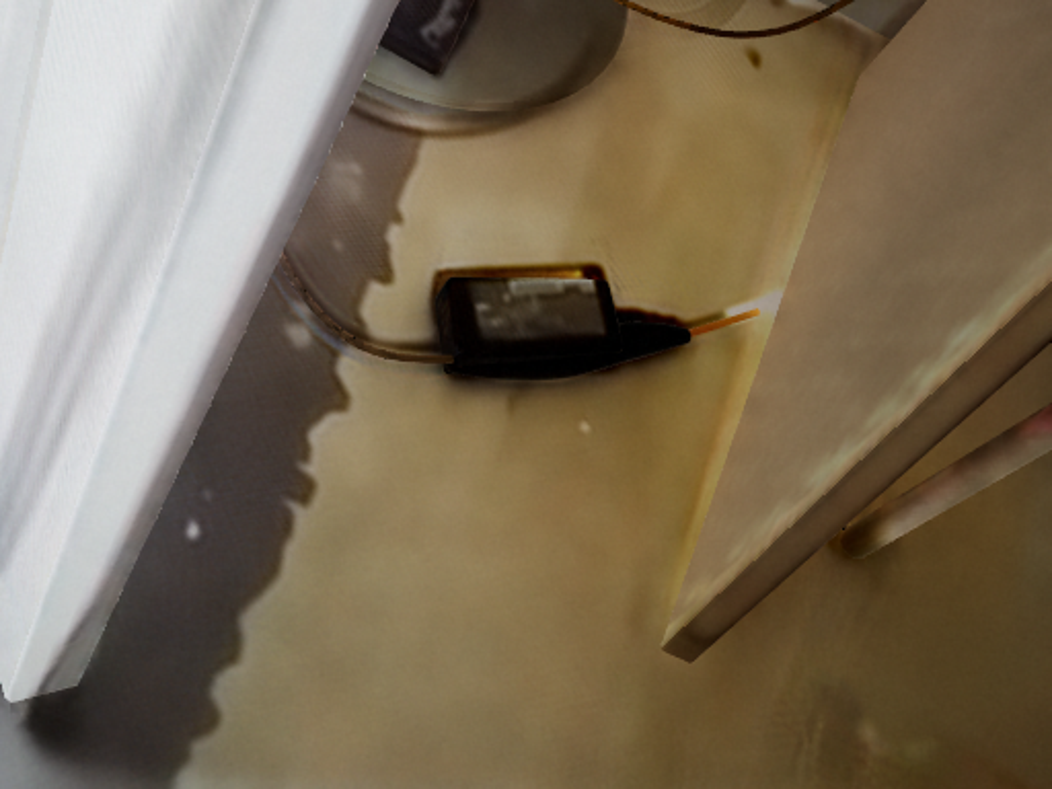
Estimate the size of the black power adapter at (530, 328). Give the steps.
Real size ≈ 15.9 cm
Endpoints: (438, 328), (688, 328)
Size in the image = 688 − 438 = 250 px
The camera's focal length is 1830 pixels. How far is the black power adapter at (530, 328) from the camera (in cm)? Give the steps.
Depth = focal length × real size / size in the image = 1830 × 15.9 / 250 = 116.4 cm
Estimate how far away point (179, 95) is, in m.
0.466
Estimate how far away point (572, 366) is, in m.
1.089
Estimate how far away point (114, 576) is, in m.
0.746
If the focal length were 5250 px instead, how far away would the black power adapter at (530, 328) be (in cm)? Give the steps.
Depth = focal length × real size / size in the image = 5250 × 15.9 / 250 = 333.9 cm
